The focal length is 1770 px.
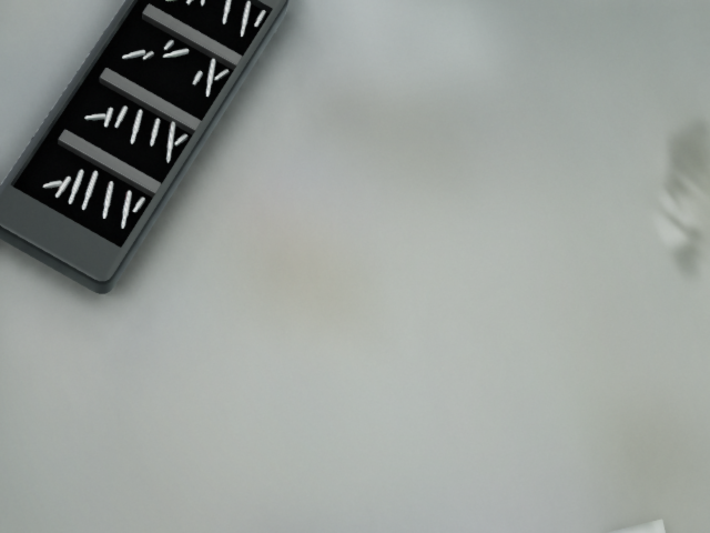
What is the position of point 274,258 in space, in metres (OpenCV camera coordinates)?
(-0.032, -0.003, 0.702)

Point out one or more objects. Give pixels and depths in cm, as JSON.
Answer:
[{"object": "black screwdriver bit case", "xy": [101, 126], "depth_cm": 69.6}]

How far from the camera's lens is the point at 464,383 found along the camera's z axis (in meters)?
0.697

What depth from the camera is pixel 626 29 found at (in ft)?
2.486

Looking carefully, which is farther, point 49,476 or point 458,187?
point 458,187

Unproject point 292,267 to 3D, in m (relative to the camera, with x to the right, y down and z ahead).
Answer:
(-0.025, 0.000, 0.701)

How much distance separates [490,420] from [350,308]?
71 millimetres

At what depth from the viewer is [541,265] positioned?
0.717m

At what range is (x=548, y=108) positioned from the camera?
740 mm

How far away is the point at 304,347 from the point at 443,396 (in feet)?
0.189

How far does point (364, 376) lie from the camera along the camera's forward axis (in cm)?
69.2

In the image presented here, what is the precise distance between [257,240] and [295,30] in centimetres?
9.4

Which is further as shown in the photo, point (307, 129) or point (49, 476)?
point (307, 129)

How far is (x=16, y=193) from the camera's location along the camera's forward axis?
0.676 metres

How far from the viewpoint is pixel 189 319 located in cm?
68.8

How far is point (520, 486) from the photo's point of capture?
687 mm

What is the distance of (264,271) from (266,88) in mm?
79
